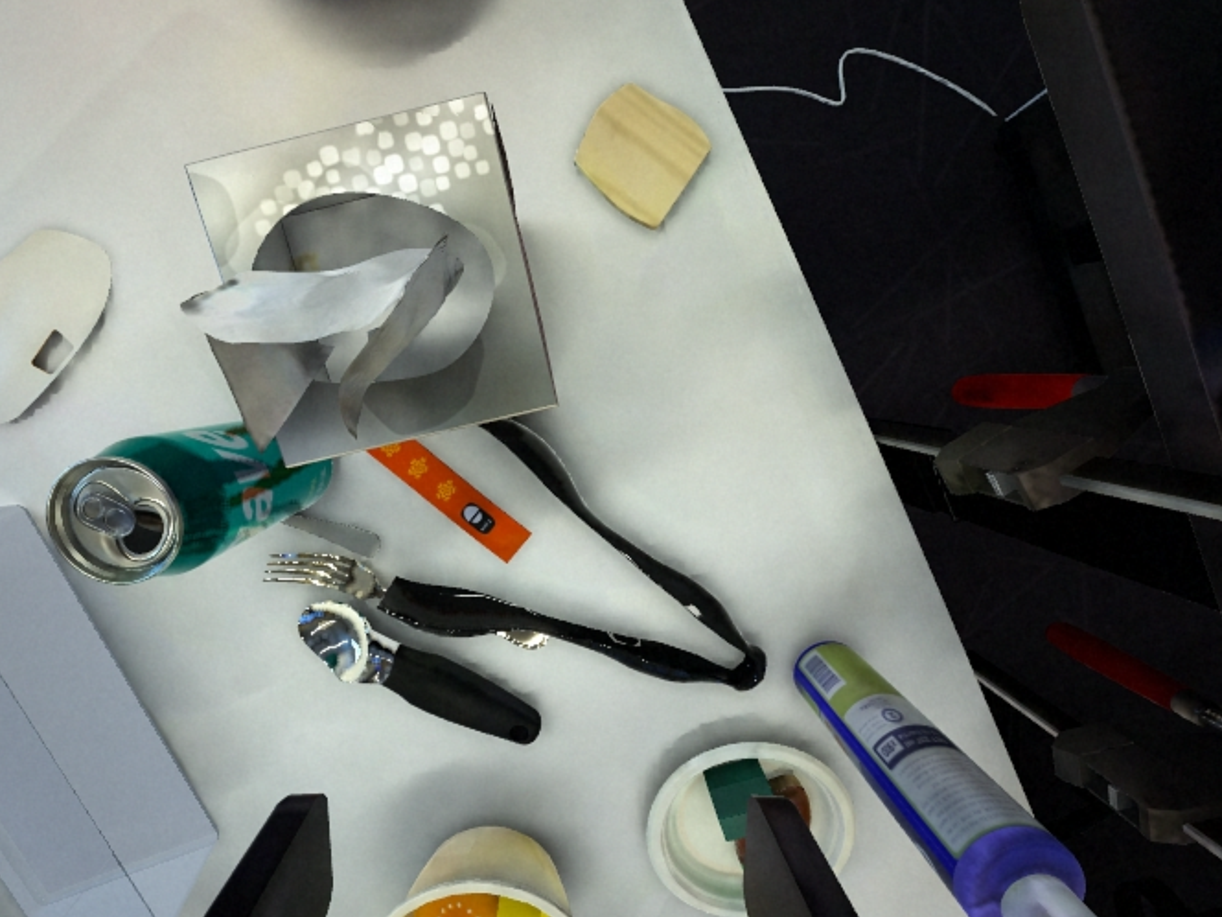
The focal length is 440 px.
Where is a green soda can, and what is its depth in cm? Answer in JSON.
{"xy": [168, 479], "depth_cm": 18.2}
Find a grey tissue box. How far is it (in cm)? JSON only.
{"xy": [433, 323], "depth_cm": 21.0}
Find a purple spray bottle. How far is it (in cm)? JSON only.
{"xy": [902, 746], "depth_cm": 23.1}
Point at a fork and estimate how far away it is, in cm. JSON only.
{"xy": [363, 577], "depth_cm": 30.6}
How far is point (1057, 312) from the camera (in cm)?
101.7
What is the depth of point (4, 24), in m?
0.265
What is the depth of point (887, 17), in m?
0.936
